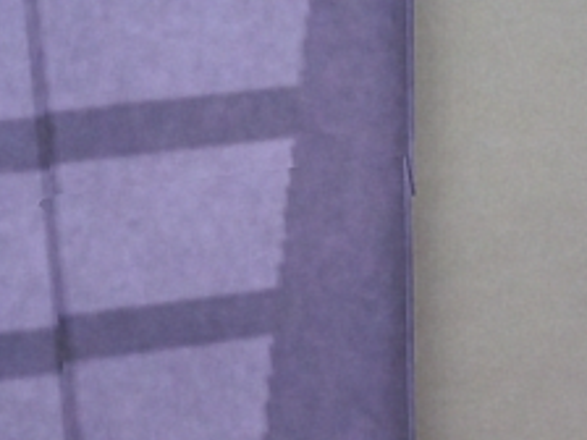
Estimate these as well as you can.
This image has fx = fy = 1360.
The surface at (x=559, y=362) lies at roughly 18.8 cm from the camera.
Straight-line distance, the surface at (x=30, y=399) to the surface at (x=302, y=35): 6.2 cm.
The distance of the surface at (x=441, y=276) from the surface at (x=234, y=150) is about 3.4 cm.
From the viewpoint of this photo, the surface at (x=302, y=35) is 18.9 cm away.
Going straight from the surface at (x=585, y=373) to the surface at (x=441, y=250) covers 2.7 cm.
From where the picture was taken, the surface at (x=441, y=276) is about 19.0 cm away.
